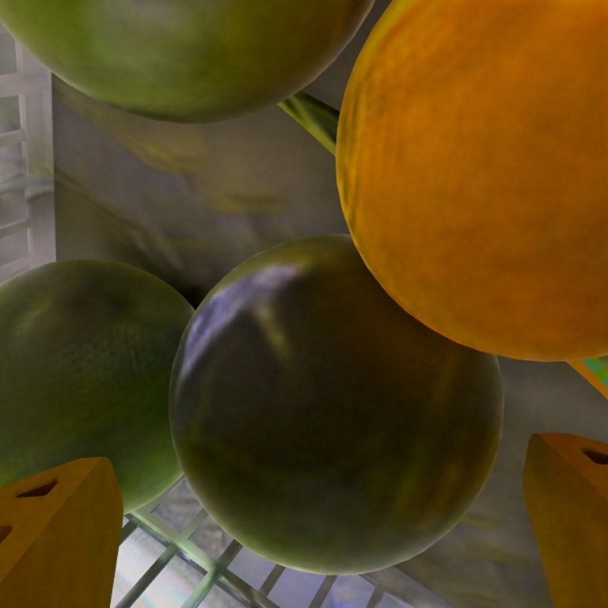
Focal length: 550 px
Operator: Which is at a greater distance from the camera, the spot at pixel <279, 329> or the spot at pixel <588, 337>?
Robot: Given the spot at pixel <279, 329> and the spot at pixel <588, 337>, the farther one from the lens is the spot at pixel <279, 329>.
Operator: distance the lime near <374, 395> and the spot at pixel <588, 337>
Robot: The spot at pixel <588, 337> lies at a distance from the lime near <374, 395> of about 2.7 centimetres.
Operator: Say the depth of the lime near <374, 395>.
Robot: Relative to the camera, the lime near <374, 395> sits at a depth of 7.3 centimetres.
